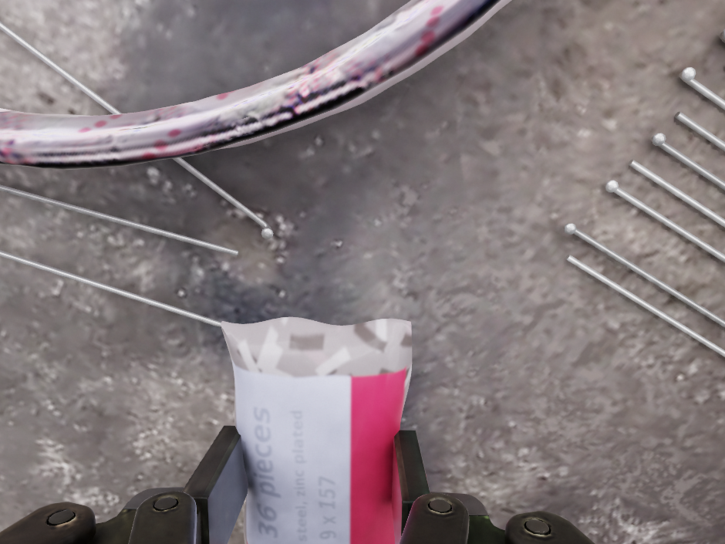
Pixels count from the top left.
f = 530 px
From where the picture was taken, pixel (118, 150) is about 17.0 cm away.
Judging by eye, pixel (112, 288) is 24.6 cm from the camera.
Measured from the camera, the farther of pixel (634, 270) and pixel (230, 93) is pixel (634, 270).
Pixel (369, 523) is at a depth of 15.4 cm.
Depth-wise, of pixel (321, 439) and the thin metal rod at (14, 258), the nearer is pixel (321, 439).
